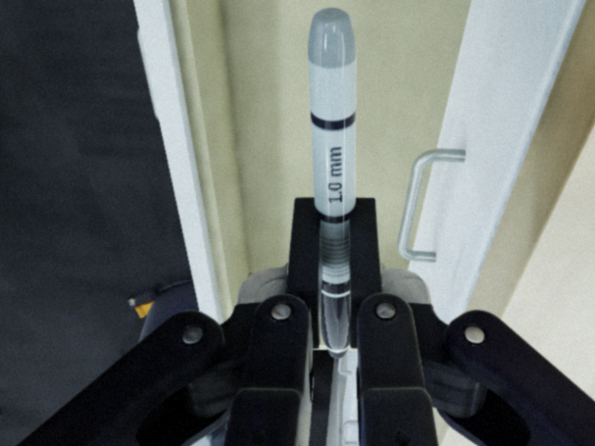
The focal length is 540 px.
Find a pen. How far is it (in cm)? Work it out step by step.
Location: (332, 181)
Edges: (311, 146), (355, 146)
Span in the image = 355 - 311 = 44 px
True span ≈ 1.1 cm
Depth = focal length * true span / span in the image = 540 * 1.1 / 44 = 13.5 cm
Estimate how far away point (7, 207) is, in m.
1.492
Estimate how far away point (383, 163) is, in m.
0.587
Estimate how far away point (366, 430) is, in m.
0.092
